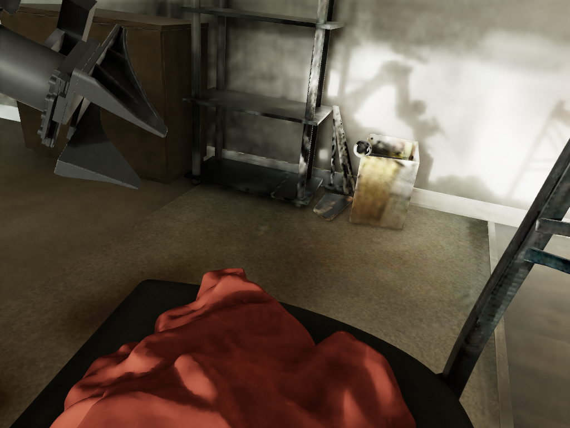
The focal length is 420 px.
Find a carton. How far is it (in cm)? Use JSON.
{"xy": [384, 194], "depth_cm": 173.5}
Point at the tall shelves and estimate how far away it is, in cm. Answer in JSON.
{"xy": [263, 178], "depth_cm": 203.2}
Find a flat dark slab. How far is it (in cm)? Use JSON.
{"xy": [329, 204], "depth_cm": 192.9}
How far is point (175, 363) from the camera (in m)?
0.288
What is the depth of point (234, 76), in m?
2.045
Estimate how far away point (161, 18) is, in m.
1.893
